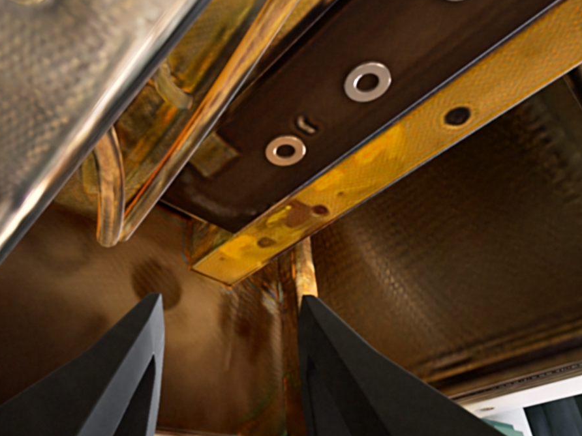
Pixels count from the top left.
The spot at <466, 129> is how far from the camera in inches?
12.0
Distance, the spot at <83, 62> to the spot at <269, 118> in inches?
7.9
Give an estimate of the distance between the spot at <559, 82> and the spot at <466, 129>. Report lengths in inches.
4.0
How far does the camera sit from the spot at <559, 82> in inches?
14.1
